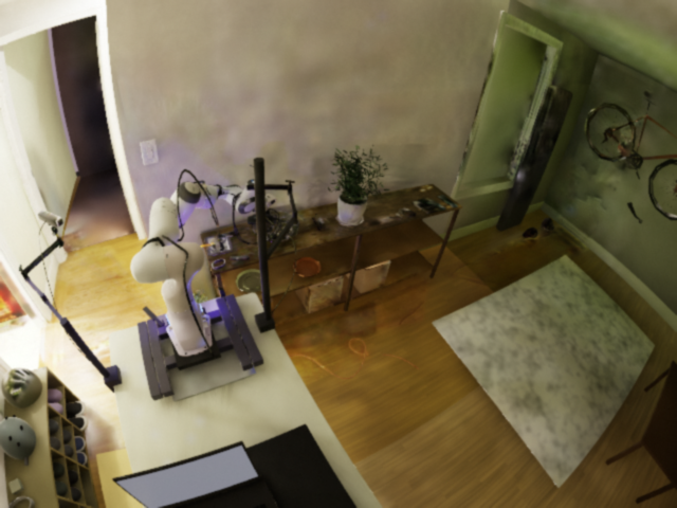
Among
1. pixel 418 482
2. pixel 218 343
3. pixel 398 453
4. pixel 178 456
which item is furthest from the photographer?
pixel 398 453

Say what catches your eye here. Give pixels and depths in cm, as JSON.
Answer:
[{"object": "potted plant", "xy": [353, 205], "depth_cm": 188.5}, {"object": "reddish-brown saucer", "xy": [310, 266], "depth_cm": 217.1}]

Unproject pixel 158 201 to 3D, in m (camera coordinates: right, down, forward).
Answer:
(-0.665, -0.193, 1.083)

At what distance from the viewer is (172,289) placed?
101.9 centimetres

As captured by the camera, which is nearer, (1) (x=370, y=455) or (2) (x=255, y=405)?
(2) (x=255, y=405)

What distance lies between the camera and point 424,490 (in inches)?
58.71

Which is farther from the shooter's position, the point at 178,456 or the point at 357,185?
the point at 357,185

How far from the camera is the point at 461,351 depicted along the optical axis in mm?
2251

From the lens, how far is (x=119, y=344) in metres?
1.14

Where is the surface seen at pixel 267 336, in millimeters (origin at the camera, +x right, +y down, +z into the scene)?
(-291, 334, 1295)

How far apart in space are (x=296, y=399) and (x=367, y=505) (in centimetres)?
45.3

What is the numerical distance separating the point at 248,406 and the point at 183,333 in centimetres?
34.9

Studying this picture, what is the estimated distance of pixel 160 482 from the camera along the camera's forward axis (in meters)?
0.59

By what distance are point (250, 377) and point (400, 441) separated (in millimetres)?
1122

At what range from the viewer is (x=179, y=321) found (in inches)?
42.65

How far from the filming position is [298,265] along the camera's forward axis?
7.109 feet

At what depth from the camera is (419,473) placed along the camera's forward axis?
1.57m

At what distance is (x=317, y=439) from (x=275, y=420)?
16.0 centimetres
